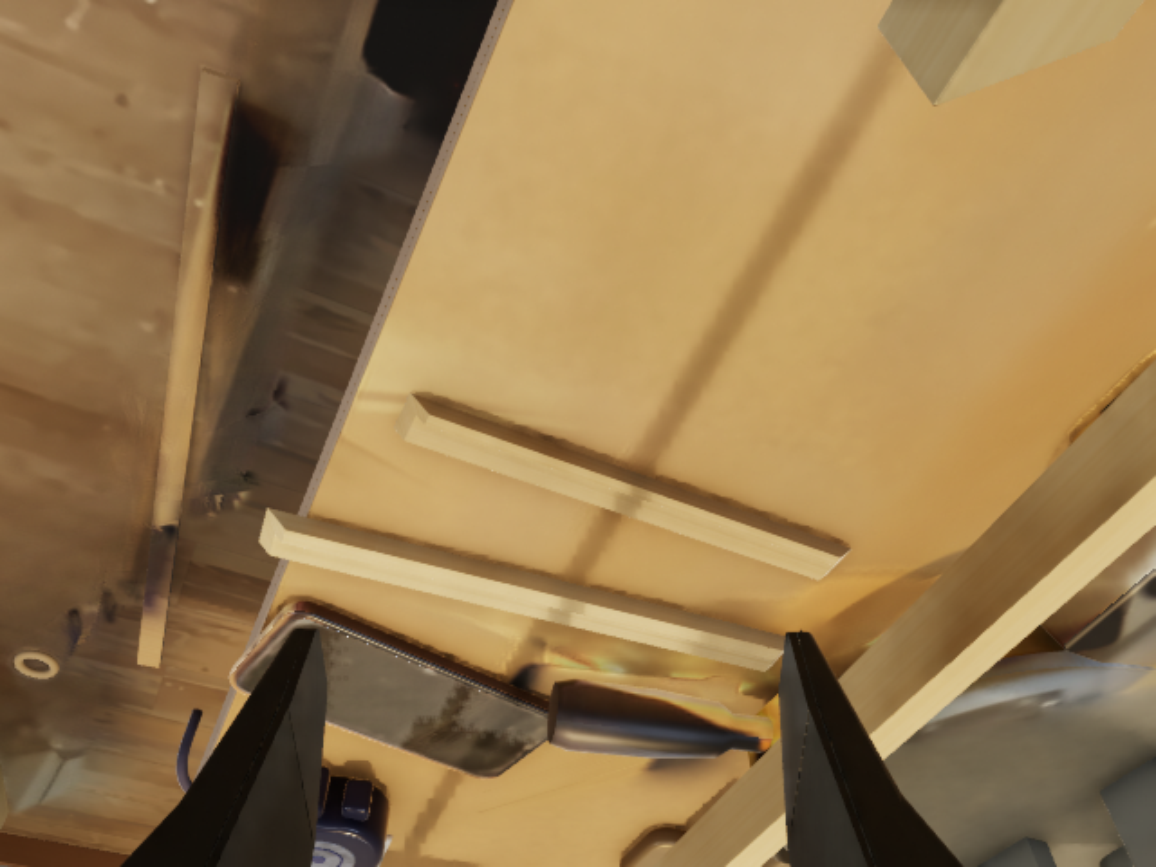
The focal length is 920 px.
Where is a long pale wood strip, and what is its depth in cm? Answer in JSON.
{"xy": [905, 672], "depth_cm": 23.3}
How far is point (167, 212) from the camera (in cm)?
119.1
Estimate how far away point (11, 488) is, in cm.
150.4
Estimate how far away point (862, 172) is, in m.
0.31
